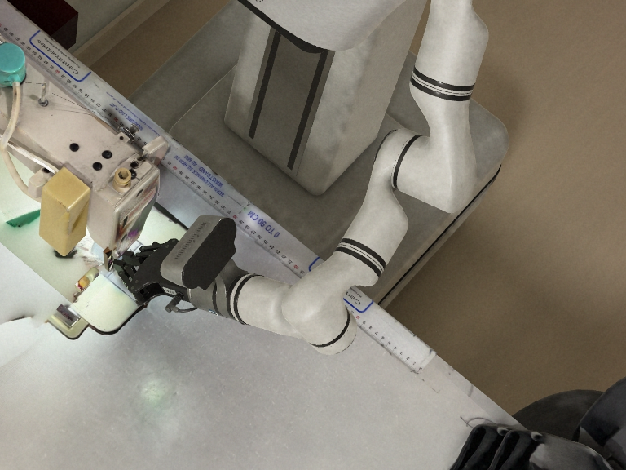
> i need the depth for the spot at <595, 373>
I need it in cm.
The depth is 354 centimetres.
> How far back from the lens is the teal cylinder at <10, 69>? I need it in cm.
Estimated at 241 centimetres.
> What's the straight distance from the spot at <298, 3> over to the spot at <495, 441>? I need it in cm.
Roughly 57 centimetres.
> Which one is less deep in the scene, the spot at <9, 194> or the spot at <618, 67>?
Looks like the spot at <9, 194>.
